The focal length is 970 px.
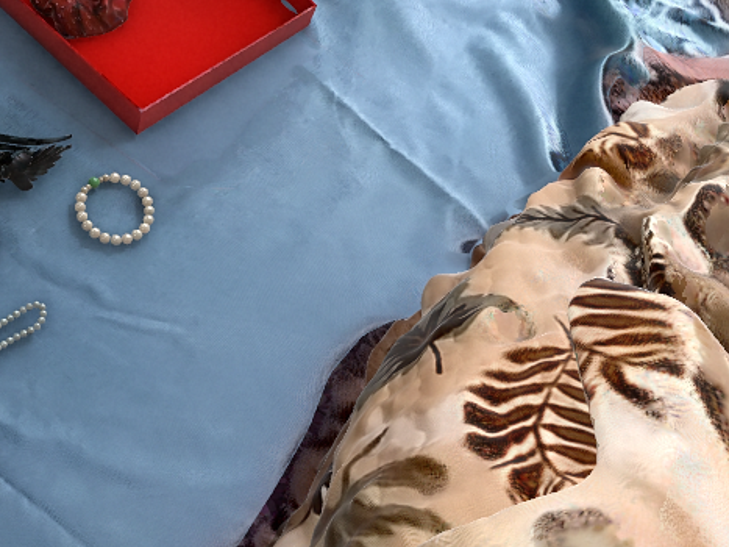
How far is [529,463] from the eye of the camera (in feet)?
2.002

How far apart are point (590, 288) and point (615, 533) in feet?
0.540

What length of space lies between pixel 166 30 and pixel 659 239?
1.714ft

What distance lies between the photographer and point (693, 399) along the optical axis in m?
0.482

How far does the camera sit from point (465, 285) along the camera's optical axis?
773mm

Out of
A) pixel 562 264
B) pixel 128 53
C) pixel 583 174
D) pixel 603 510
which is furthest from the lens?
pixel 128 53

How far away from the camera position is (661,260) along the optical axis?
755mm

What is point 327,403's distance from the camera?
0.853 metres

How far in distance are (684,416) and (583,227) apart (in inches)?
14.51

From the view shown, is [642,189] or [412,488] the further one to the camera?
[642,189]

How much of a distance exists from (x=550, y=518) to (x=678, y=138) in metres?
0.578

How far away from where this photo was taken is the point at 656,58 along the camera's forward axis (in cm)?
111.1

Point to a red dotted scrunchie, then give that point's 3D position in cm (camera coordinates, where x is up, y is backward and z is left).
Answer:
(86,10), at (24.9, -92.0, 26.3)

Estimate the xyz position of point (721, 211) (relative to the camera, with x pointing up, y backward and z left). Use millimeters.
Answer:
(51, -800, -295)

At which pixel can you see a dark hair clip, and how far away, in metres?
(0, 163), 0.831 metres

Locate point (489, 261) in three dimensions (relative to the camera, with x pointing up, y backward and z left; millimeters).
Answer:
(10, -799, -103)

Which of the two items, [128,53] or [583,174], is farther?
[128,53]

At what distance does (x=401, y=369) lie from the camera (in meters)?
0.731

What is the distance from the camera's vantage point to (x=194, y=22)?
3.229ft

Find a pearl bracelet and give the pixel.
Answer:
[91,182]
